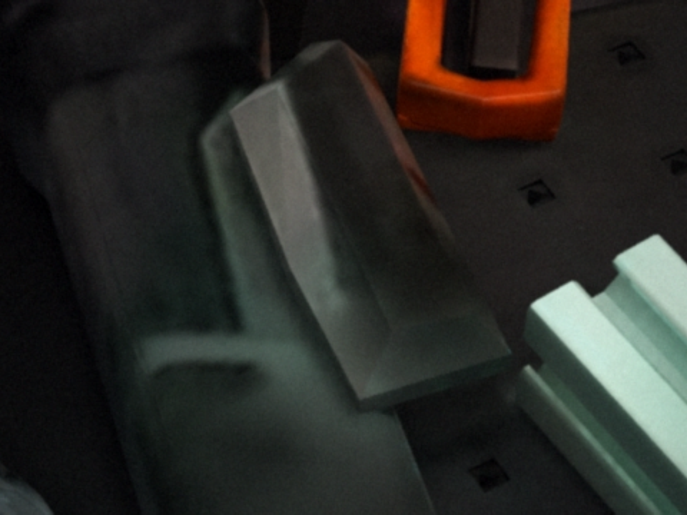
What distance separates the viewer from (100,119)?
0.443 meters

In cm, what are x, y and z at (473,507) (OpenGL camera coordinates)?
(2.0, -3.8, -42.5)

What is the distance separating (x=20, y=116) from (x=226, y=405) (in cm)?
7.5

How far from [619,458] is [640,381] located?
1.9 centimetres

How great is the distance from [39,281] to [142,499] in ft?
0.188

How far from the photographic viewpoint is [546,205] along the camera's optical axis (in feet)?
1.516

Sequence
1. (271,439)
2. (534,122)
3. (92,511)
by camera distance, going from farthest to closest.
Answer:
(534,122) → (92,511) → (271,439)

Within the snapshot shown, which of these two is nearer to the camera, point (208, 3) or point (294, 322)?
point (294, 322)

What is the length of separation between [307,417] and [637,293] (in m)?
0.055

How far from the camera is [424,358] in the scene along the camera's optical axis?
1.335 feet

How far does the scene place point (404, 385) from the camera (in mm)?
407

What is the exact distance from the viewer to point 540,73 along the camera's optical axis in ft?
1.526

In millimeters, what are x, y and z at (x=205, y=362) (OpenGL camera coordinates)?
(-20, -16, -414)

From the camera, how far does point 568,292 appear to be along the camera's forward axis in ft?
1.366

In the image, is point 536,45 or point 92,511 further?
point 536,45

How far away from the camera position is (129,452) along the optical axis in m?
0.427

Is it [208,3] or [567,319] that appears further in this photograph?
[208,3]

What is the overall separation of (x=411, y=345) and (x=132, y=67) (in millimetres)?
76

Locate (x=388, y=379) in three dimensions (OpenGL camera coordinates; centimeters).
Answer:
(0.7, -1.8, -40.6)

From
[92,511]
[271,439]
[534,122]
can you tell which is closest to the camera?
[271,439]

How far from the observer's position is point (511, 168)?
1.532 feet

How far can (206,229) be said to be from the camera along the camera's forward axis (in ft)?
1.409
